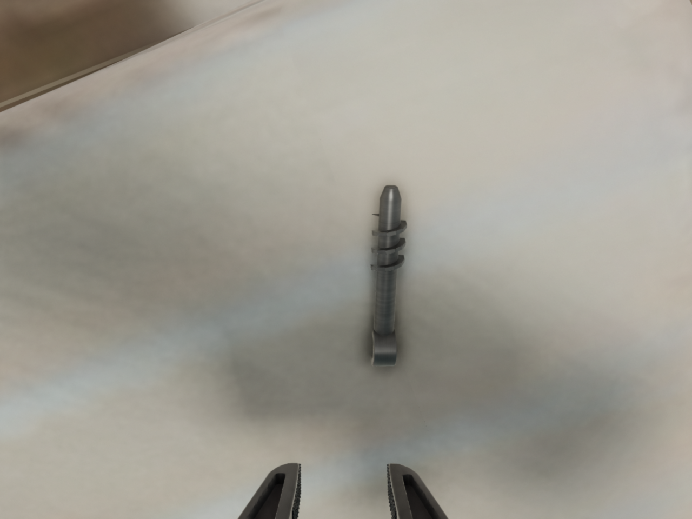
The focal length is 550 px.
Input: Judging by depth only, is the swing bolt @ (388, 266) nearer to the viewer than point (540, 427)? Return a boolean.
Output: True
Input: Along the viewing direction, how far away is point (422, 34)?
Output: ~16.3 centimetres
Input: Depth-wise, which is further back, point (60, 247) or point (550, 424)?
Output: Point (550, 424)
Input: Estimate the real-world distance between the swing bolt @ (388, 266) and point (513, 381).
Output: ~7.0 centimetres
